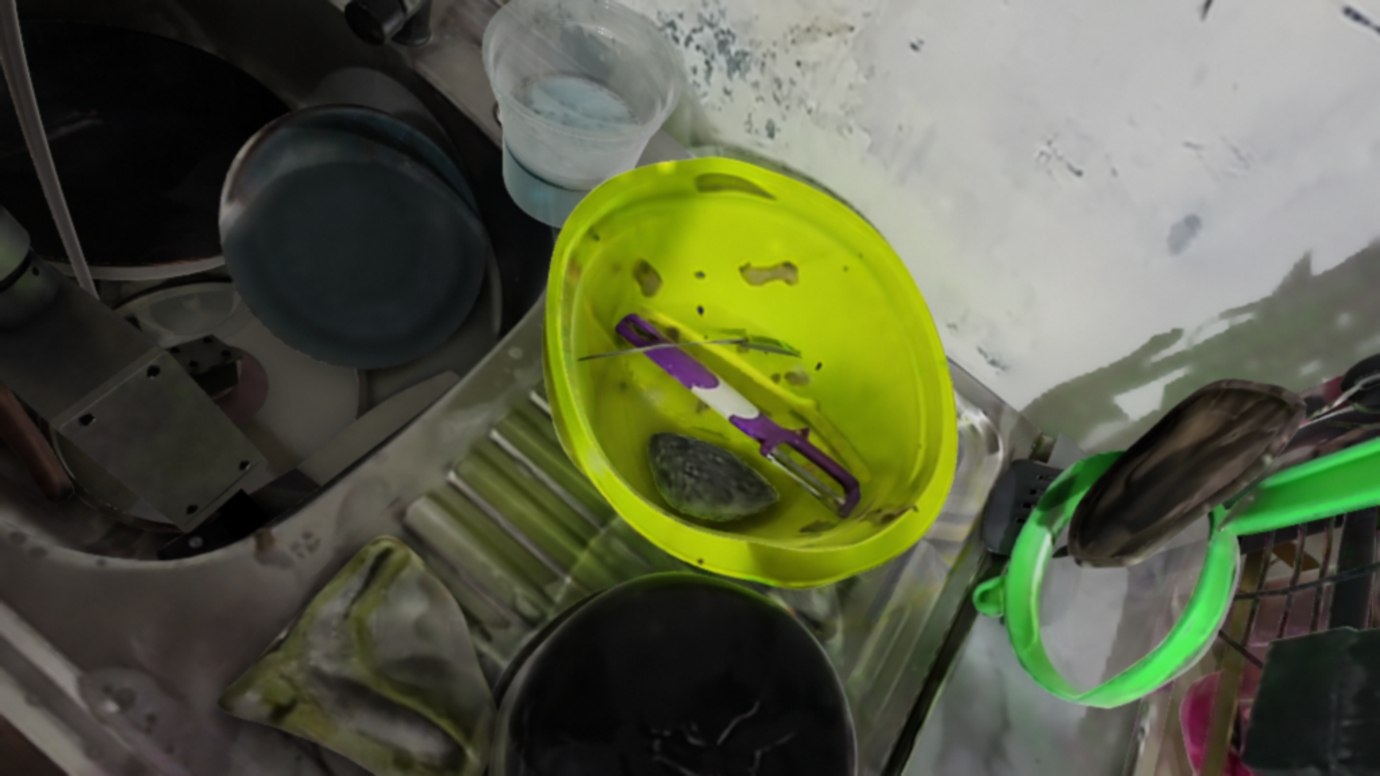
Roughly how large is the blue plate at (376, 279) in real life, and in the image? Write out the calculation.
Real size ≈ 18.1 cm
Opposite edges: (289, 112), (413, 359)
Apparent size = √((413 - 289)² + (359 - 112)²) = 276 px
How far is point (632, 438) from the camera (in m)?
0.458
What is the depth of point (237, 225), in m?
0.485
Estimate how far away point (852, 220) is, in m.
0.469
